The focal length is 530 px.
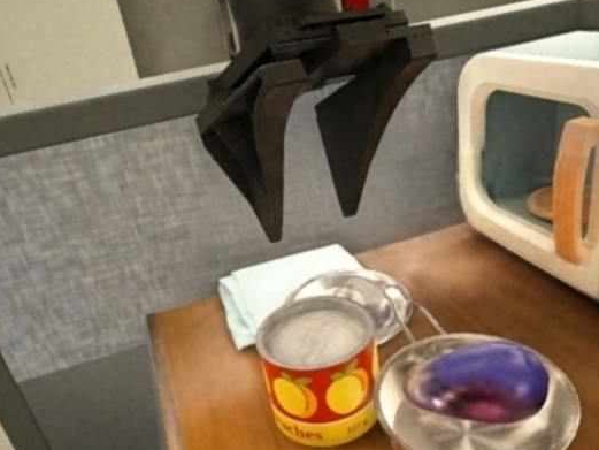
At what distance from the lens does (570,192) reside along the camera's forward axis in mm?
321

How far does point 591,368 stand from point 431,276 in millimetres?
137

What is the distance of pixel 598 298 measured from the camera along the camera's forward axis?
13.62 inches

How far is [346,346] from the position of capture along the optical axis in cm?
27.8

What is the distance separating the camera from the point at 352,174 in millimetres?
337

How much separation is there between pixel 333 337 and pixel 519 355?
0.307 feet

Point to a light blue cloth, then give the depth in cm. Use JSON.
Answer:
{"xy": [250, 310], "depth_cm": 39.8}

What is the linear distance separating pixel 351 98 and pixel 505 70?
0.129 m

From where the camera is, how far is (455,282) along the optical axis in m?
0.399

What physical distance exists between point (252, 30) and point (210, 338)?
0.706 feet

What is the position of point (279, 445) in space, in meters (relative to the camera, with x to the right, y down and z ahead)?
(-0.011, 0.120, 0.283)

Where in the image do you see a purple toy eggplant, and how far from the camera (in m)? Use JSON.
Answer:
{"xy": [519, 391], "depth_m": 0.248}

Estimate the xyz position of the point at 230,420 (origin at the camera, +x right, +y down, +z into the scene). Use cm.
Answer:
(-4.0, 11.4, 30.6)

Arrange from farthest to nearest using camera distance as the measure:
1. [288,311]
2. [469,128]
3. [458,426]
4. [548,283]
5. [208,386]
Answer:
[469,128] → [548,283] → [208,386] → [288,311] → [458,426]

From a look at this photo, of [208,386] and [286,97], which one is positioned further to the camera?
[208,386]

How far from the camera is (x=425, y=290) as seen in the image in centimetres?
39.6

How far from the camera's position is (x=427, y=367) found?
276 millimetres

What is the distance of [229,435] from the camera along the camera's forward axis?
0.296 metres

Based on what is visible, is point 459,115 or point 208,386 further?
point 459,115
